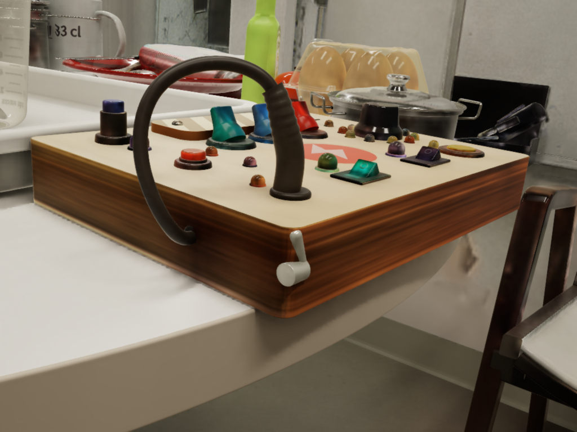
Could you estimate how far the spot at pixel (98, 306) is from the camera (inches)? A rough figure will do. Estimated at 7 inches.
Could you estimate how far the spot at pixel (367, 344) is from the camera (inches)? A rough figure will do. Estimated at 64 inches.
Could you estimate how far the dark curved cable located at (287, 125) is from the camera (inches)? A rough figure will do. Estimated at 7 inches.
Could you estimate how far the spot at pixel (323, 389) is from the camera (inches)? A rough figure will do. Estimated at 56 inches.
